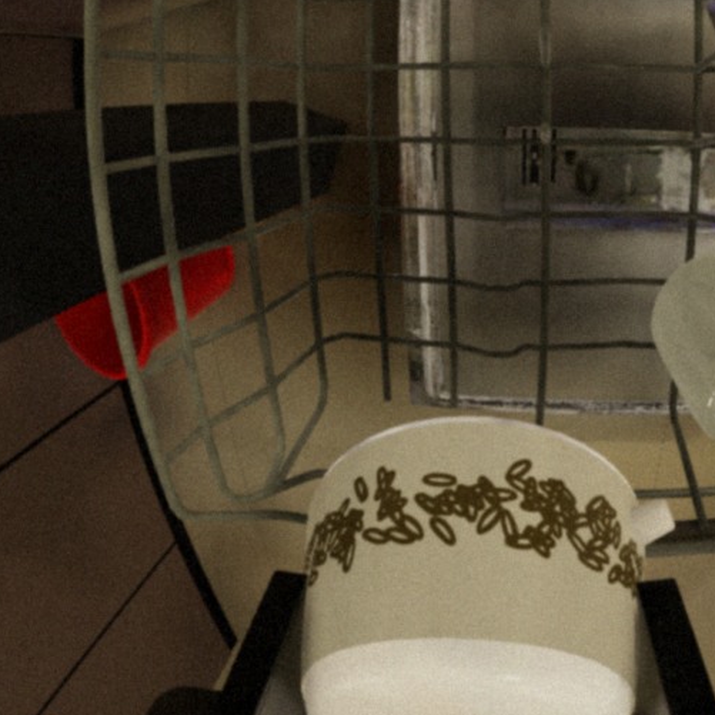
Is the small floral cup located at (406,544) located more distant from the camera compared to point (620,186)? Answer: No
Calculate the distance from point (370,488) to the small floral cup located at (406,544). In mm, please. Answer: 14 millimetres
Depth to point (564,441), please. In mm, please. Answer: That's 89 millimetres.
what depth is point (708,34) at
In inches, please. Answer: Its depth is about 15.8 inches.
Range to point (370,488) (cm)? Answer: Point (370,488) sits about 8.9 centimetres away.
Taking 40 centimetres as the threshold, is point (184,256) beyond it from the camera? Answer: No
